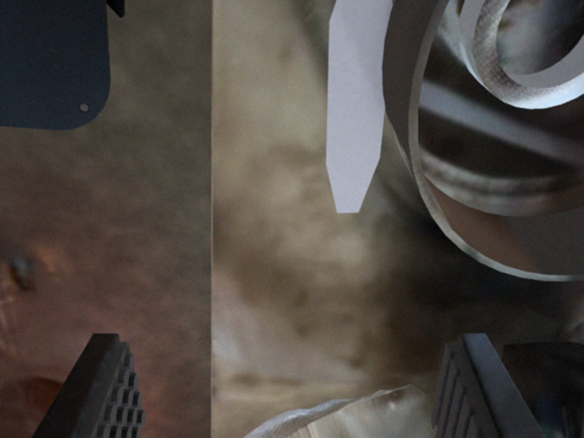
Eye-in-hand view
Depth reading at the white tape ring seen at (x=485, y=12), in mm?
Answer: 137 millimeters
From the camera, how far is pixel (x=382, y=400), in mm?
Answer: 247 millimeters
i need the depth for pixel (x=518, y=400)
Use mm.
Answer: 87 millimeters
